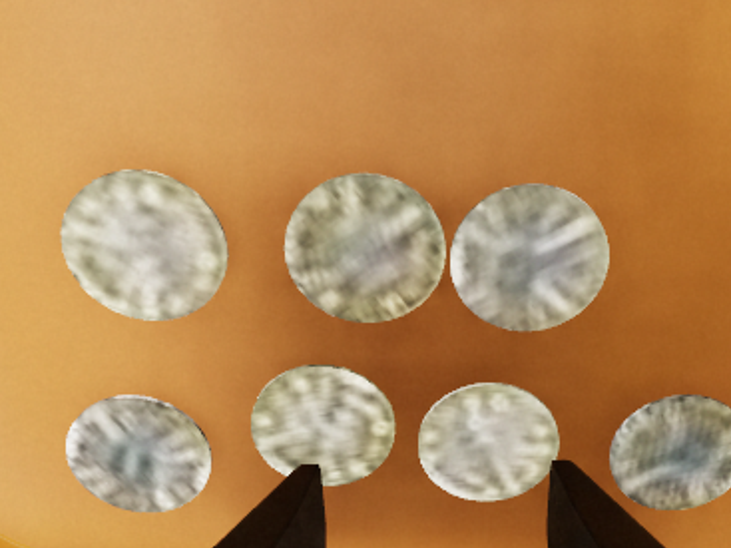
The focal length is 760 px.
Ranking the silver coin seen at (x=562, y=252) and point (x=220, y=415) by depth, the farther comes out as point (x=220, y=415).
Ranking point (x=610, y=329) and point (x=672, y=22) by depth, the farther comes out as point (x=610, y=329).
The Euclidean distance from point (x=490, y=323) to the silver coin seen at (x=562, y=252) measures 0.017 m.
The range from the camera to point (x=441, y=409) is 0.131 m.
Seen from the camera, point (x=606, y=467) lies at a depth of 0.137 m.
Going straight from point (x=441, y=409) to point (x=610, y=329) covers 0.032 m.
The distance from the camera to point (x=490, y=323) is 0.124 m.
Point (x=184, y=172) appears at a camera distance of 0.119 m.
